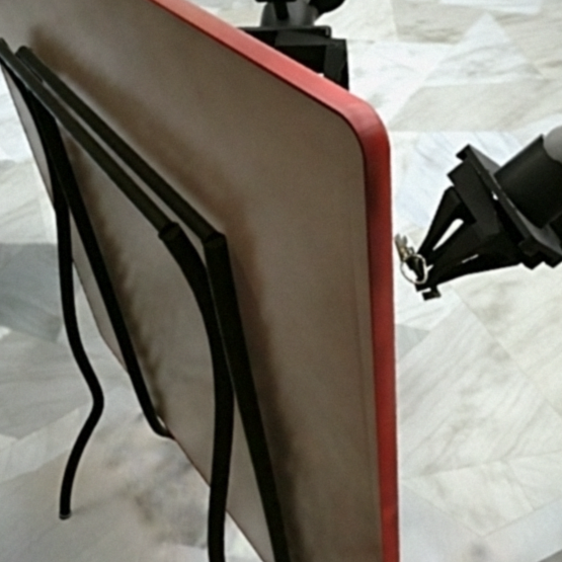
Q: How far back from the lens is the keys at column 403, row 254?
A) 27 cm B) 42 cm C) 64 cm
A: C
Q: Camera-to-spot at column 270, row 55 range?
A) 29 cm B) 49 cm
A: B
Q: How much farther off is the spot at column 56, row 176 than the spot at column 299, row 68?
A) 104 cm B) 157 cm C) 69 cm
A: C
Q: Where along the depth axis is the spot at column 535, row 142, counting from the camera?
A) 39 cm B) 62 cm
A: B
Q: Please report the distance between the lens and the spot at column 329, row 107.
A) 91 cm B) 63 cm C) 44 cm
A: C
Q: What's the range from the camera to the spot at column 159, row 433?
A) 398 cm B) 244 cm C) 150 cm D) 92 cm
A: C
